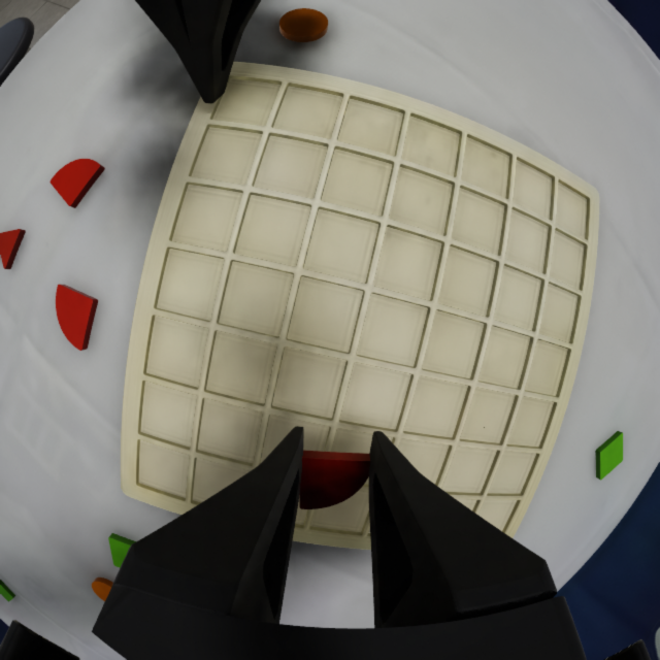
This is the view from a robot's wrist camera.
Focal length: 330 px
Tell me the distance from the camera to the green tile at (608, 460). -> 0.155 metres
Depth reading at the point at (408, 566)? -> 0.078 metres
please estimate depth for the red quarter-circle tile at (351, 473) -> 0.110 metres
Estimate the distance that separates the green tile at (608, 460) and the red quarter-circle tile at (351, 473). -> 0.187 metres
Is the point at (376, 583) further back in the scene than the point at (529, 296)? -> No
